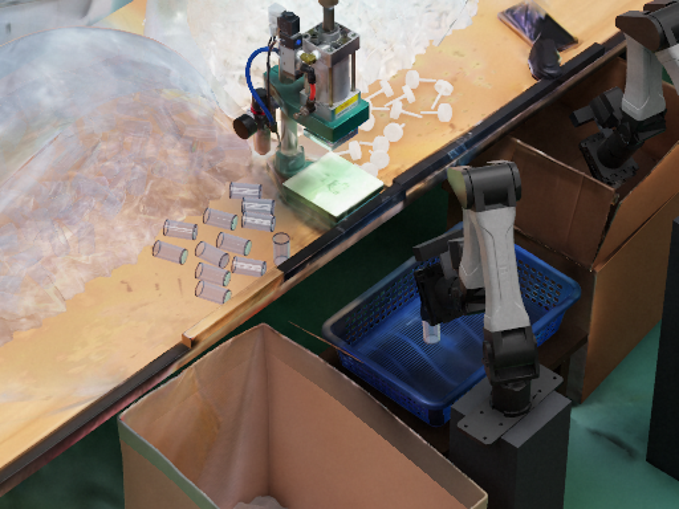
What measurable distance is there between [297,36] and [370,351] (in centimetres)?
61.6

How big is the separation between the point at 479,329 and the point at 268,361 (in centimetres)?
40.0

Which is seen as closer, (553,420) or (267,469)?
(553,420)

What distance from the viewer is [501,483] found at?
3.897 metres

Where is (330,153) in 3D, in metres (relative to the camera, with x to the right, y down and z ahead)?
(-0.015, -0.182, 4.292)

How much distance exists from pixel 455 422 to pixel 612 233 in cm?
70.0

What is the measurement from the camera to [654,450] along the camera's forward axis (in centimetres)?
459.7

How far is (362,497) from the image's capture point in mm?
4161

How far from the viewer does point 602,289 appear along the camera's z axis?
4545 millimetres

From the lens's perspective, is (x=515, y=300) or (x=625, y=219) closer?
(x=515, y=300)

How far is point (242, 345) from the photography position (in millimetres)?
4104

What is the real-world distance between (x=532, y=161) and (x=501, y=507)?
31.84 inches

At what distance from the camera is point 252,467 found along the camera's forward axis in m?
4.328

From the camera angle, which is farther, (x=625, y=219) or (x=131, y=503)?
(x=625, y=219)

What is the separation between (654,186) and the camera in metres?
4.499

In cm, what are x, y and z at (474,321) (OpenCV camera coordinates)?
(24.3, 12.1, 431.7)

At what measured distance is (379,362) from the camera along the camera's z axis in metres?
4.238
